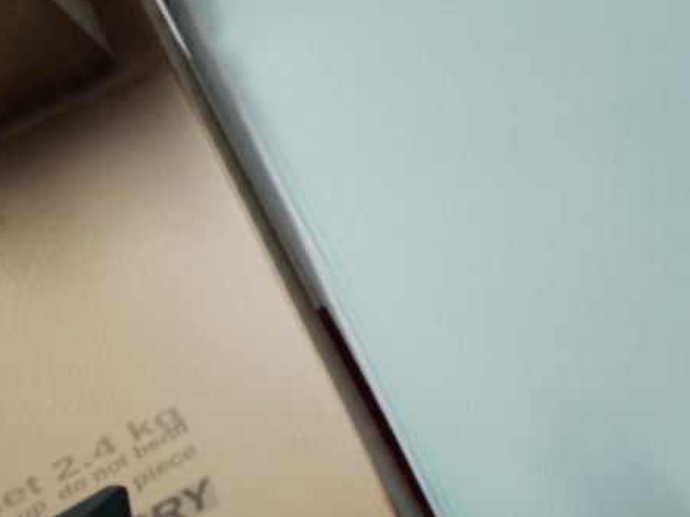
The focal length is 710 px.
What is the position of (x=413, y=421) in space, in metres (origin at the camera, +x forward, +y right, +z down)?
(0.374, 0.036, 0.083)

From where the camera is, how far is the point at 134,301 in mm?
353

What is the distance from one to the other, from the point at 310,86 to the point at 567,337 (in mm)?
198

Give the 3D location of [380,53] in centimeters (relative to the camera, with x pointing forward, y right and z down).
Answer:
(40.2, 2.1, -11.8)

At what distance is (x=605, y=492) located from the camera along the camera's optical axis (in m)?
0.359

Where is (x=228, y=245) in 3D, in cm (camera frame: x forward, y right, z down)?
(35.3, -5.7, -0.7)

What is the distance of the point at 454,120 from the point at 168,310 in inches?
7.20

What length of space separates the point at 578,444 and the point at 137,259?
0.239 m

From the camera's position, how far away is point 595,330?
36.9 centimetres

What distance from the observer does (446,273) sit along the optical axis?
38.2 cm

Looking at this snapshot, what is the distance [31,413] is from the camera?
35.0 centimetres

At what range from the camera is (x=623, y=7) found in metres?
0.390

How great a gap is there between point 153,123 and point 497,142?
184 millimetres

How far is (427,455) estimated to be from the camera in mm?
371

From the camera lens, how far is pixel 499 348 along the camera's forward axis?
1.227ft

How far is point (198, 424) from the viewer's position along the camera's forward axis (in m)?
0.343
